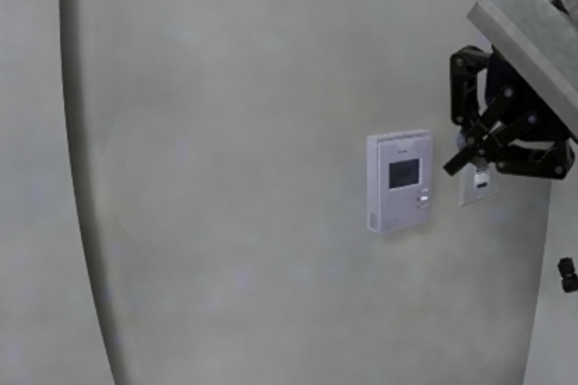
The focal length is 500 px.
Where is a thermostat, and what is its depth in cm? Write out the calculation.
Position in the image: (404, 179)
Endpoints: (399, 132), (399, 228)
Span in pixels = 228 - 132 = 96 px
Actual span ~ 11.6 cm
Depth = focal length * actual span / span in pixels = 500 * 11.6 / 96 = 60.4 cm
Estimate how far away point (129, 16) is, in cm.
42.1
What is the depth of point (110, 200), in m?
0.445
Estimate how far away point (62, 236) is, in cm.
40.6
